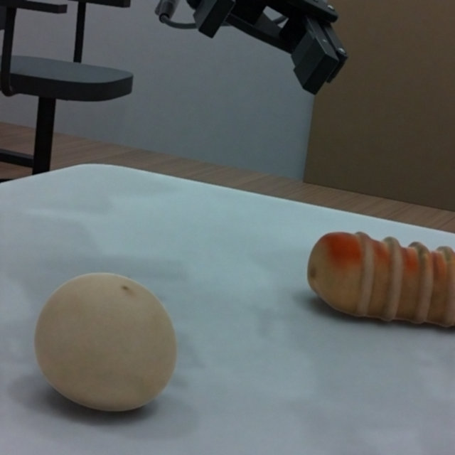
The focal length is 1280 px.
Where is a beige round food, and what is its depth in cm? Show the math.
Position in the image: (75, 333)
Endpoints: (34, 341), (177, 341)
Apparent size = 177 - 34 = 143 px
True size ≈ 5.9 cm
Distance = focal length * true size / apparent size = 1280 * 5.9 / 143 = 52.8 cm
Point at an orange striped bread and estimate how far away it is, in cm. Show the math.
Position in the image: (421, 282)
Endpoints: (377, 317), (390, 236)
Apparent size = sqrt((390 - 377)^2 + (317 - 236)^2) = 82 px
True size ≈ 4.7 cm
Distance = focal length * true size / apparent size = 1280 * 4.7 / 82 = 73.4 cm
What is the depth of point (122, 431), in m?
0.51
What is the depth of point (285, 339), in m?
0.66
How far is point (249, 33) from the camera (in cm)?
57.6
